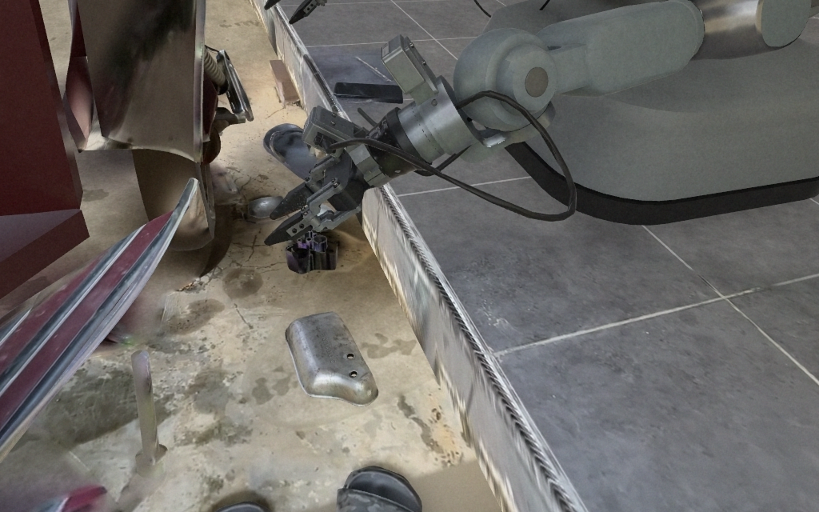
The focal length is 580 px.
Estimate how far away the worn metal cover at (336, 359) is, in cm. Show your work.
Actual size ≈ 10.6 cm
Edge pixels: (298, 379), (358, 349)
Size in pixels = √((358 − 298)² + (379 − 349)²) = 67 px
Depth = focal length × actual size / size in pixels = 580 × 10.6 / 67 = 91.8 cm
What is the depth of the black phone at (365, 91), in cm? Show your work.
Actual size ≈ 16.5 cm
Edge pixels: (333, 89), (402, 94)
Size in pixels = √((402 − 333)² + (94 − 89)²) = 69 px
Depth = focal length × actual size / size in pixels = 580 × 16.5 / 69 = 138.7 cm
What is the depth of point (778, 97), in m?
0.901
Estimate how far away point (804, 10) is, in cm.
65.8
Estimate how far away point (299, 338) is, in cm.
95.9
